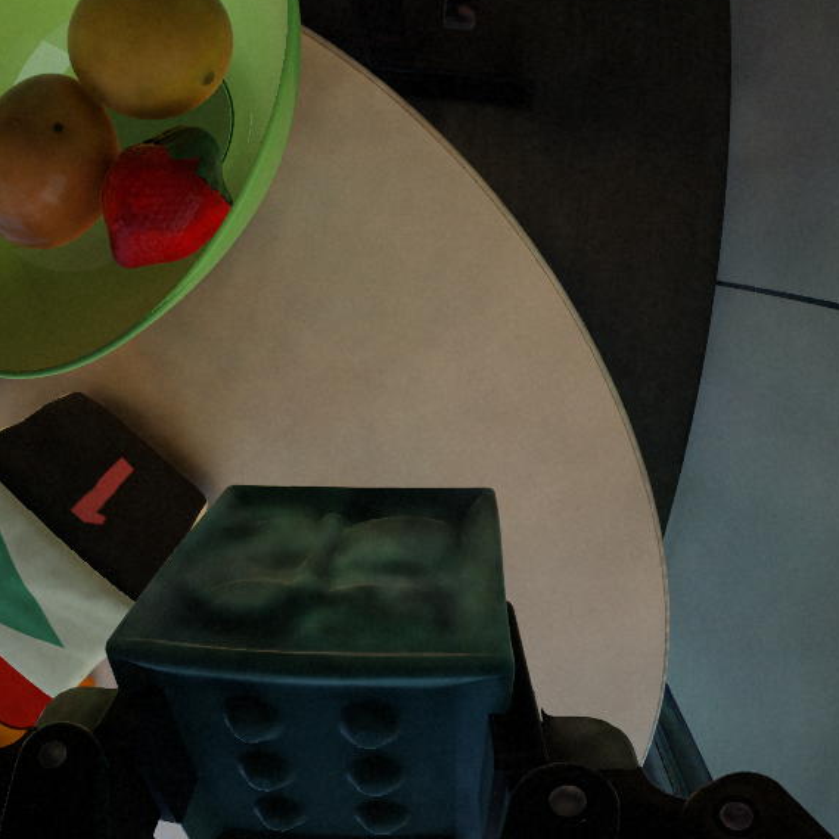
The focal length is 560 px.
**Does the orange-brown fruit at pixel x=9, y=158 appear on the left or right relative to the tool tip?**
Left, I think.

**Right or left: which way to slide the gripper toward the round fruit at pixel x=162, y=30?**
Left, as far as I can tell.

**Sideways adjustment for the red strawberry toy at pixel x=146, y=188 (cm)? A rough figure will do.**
For the red strawberry toy at pixel x=146, y=188: 7 centimeters left.

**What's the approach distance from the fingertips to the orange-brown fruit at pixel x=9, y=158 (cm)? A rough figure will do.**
6 centimeters along the approach axis.

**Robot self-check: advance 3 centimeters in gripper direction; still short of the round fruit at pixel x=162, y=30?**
Yes

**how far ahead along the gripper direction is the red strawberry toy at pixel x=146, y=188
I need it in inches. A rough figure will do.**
Close to 3 inches.

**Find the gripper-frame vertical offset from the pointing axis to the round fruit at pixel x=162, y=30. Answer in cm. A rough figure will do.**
The TCP, moving up or down in the end effector's frame to center on the round fruit at pixel x=162, y=30, needs to go 14 centimeters up.

